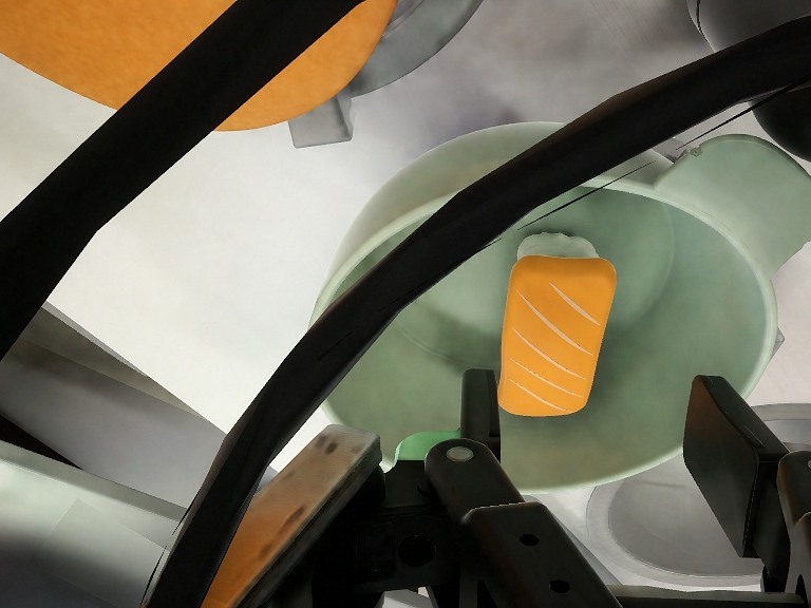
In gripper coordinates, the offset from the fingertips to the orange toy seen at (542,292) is 0.8 cm left, 1.8 cm up and 2.9 cm forward.
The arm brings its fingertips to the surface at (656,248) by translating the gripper 2.8 cm right, 2.4 cm up and 5.9 cm forward.
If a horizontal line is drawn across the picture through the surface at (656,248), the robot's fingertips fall below it.
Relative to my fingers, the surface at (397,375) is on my left.
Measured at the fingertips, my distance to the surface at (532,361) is 3.8 cm.
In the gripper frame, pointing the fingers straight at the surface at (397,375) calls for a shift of 4.9 cm left and 2.0 cm down.
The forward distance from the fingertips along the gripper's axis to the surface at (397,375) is 6.3 cm.
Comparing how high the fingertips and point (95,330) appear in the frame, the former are lower.
